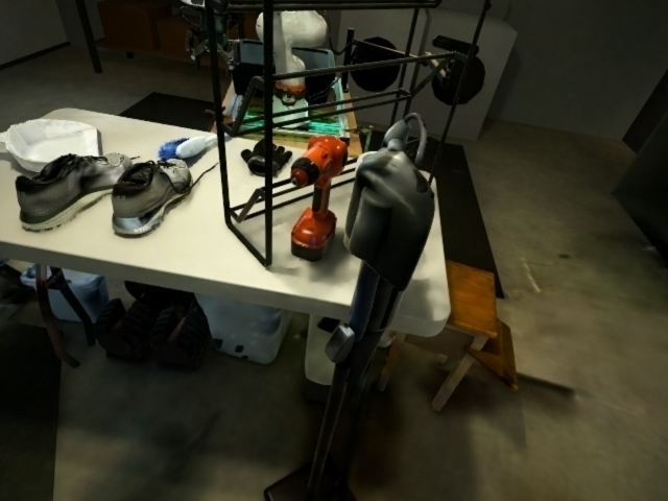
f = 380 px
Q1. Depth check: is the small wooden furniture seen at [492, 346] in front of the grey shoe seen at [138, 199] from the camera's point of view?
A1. No.

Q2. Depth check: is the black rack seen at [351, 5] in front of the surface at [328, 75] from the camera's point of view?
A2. Yes.

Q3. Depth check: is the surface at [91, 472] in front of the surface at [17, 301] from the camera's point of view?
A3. Yes.

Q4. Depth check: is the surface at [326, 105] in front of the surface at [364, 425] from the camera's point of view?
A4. Yes.

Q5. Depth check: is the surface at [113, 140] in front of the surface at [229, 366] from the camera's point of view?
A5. Yes.

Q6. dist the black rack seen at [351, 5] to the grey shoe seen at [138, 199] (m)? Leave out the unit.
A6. 0.57

